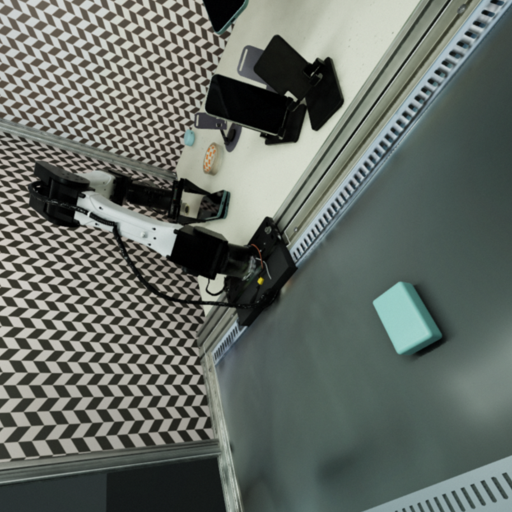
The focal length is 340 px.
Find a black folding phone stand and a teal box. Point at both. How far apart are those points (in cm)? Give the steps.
Black folding phone stand: at (278, 61), depth ≈ 54.7 cm
Teal box: at (410, 312), depth ≈ 36.7 cm
Difference in the image plane ≈ 39.8 cm
Depth difference = 54.7 - 36.7 = 18.0 cm
Straight-line distance = sqrt(difference in the image plane^2 + depth difference^2) = sqrt(39.8^2 + 18.0^2) = 43.7 cm
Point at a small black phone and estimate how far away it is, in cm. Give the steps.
Pixel: (273, 111)
Edges: (207, 92), (285, 116)
Span in pixels = sqrt((285 - 207)^2 + (116 - 92)^2) = 82 px
Actual span ≈ 14.6 cm
Depth = focal length * actual span / span in pixels = 340 * 14.6 / 82 = 60.5 cm
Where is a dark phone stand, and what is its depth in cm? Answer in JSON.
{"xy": [236, 129], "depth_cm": 88.8}
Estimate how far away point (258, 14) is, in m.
0.884
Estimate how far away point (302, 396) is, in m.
0.534
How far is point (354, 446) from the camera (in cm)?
43.8
